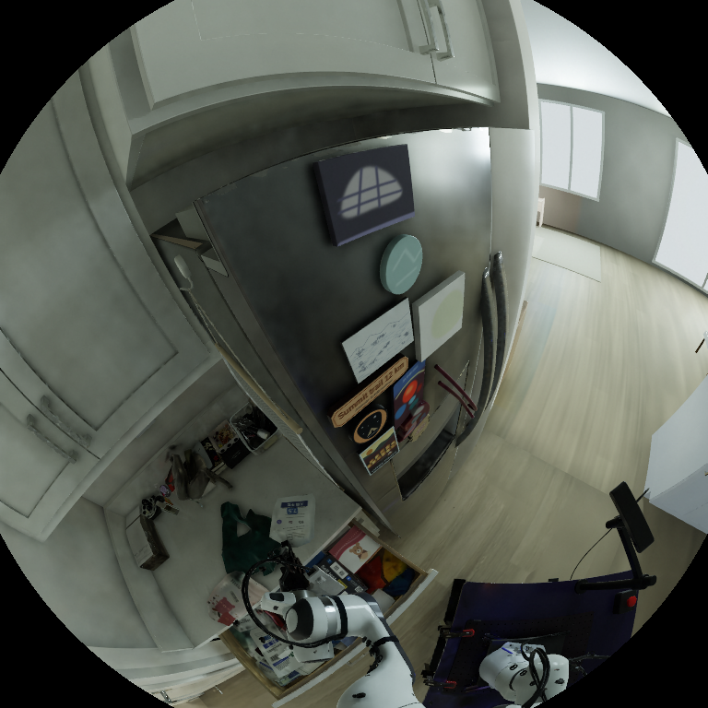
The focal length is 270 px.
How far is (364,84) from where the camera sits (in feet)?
0.816

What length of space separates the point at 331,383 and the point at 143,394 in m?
0.480

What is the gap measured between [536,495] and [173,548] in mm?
1971

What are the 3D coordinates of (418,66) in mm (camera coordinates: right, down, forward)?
(105, -469, 259)

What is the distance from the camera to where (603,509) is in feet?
3.495

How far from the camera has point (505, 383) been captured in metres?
1.974

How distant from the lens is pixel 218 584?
0.577 meters

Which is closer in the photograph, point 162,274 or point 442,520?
point 162,274

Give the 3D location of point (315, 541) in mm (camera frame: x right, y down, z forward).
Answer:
(-117, 572, 693)

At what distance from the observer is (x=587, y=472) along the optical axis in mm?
1285

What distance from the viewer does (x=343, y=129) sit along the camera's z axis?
2.811 feet

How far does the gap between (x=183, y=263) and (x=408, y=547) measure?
1727mm

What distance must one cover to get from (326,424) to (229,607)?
81.7 centimetres

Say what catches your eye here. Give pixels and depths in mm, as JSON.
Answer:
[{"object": "dark red fridge magnet", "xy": [406, 429], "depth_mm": 397}, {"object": "white packet", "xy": [292, 522], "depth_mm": 648}, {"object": "dark rectangular magnet", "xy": [354, 199], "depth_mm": 169}, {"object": "open drawer", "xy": [343, 655], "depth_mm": 474}, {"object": "sketch fridge magnet", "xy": [384, 341], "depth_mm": 272}, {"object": "plaque fridge magnet", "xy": [378, 380], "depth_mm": 292}]

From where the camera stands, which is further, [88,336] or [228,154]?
[228,154]

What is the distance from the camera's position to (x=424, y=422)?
0.463 metres

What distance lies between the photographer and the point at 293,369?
222mm

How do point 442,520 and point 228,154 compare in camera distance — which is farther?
point 442,520
